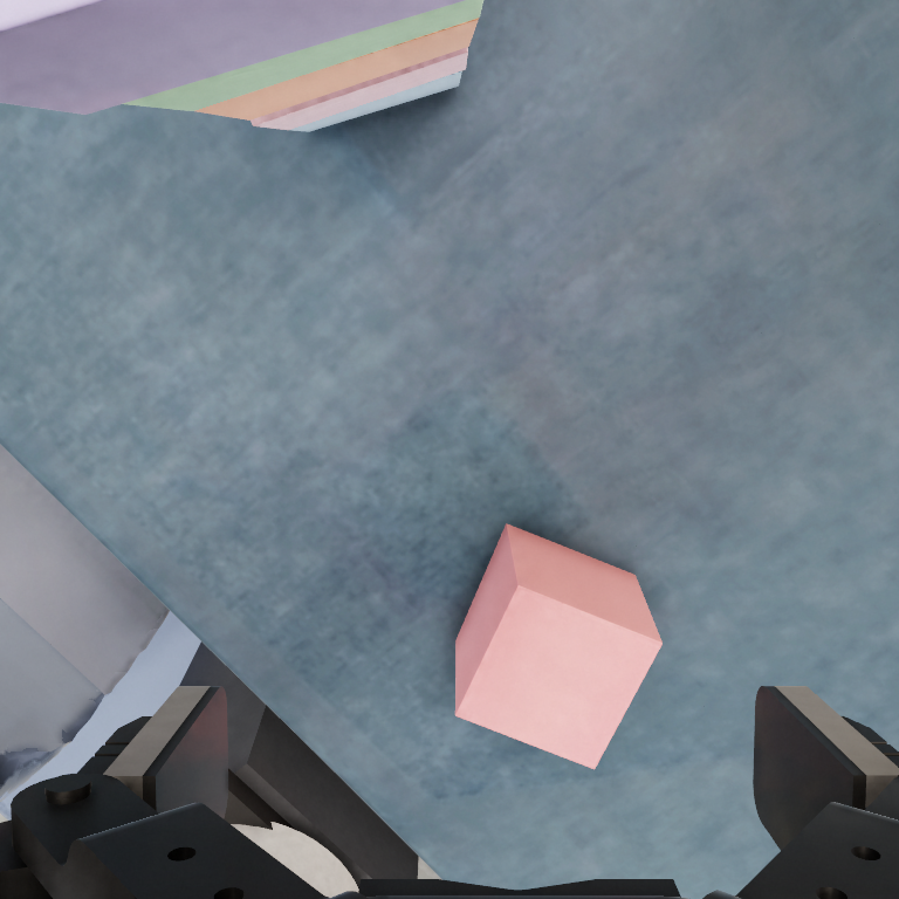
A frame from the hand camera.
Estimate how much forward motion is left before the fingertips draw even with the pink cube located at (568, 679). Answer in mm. 262 millimetres
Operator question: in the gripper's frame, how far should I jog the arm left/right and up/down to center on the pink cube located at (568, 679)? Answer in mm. right: 46 millimetres, down: 77 millimetres
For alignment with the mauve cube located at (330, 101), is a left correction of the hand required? yes
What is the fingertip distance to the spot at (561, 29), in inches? 13.4 inches
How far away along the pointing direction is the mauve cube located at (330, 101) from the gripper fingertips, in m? 0.149 metres
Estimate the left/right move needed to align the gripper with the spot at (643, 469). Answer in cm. right: 8.8 centimetres
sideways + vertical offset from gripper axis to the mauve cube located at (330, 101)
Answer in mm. left: 43 millimetres, up: 143 millimetres
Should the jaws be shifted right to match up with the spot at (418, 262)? no
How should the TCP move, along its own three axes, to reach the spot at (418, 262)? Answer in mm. left: 21 millimetres, up: 109 millimetres, forward: 290 millimetres
